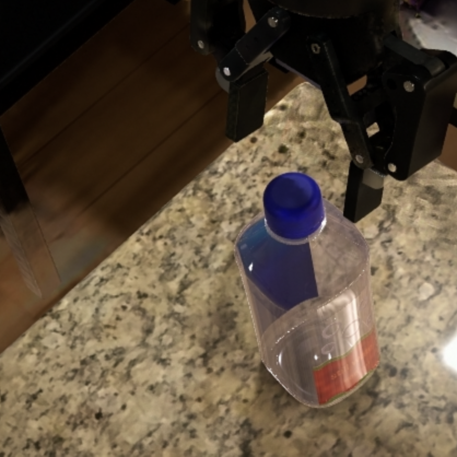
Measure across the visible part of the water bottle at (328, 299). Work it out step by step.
Real size ≈ 7.2 cm
Edge pixels: (252, 319), (372, 288)
Apparent size = √((372 - 252)² + (319 - 288)²) = 124 px
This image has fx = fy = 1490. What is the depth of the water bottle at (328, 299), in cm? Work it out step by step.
Distance from the camera = focal length · real size / apparent size = 1490 · 7.2 / 124 = 86.5 cm
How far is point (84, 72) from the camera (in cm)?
221.2
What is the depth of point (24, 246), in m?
1.85
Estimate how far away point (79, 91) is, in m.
2.19
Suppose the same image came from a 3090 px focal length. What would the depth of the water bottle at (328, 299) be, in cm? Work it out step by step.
Distance from the camera = focal length · real size / apparent size = 3090 · 7.2 / 124 = 179.4 cm
